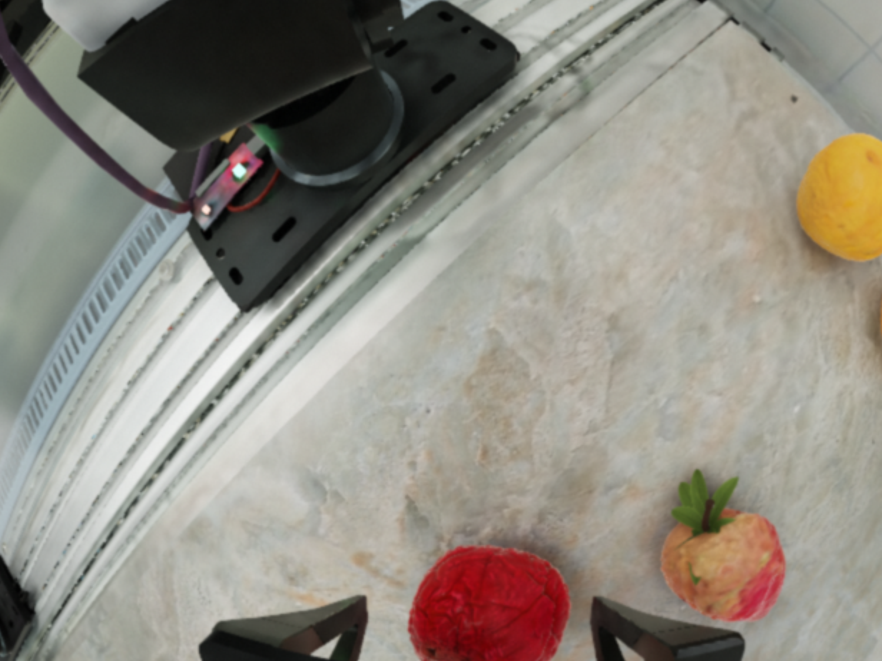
Q1. The gripper must shift which way to line up with the spot at <169, 379>, left or right?
A1. left

Q2. How much farther forward along the tool axis is the spot at <274, 610> than the fingertips?
A2. 48 mm

Q3. How far does the TCP still need to travel forward to reach the level of the spot at <169, 379>?
A3. 60 mm

Q4. Gripper needs to go left or right to reach the spot at <274, 610>?
A4. left

Q5. Determine whether the spot at <851, 63> is within 800 mm of the end-effector fingertips. True or false?
A5. true

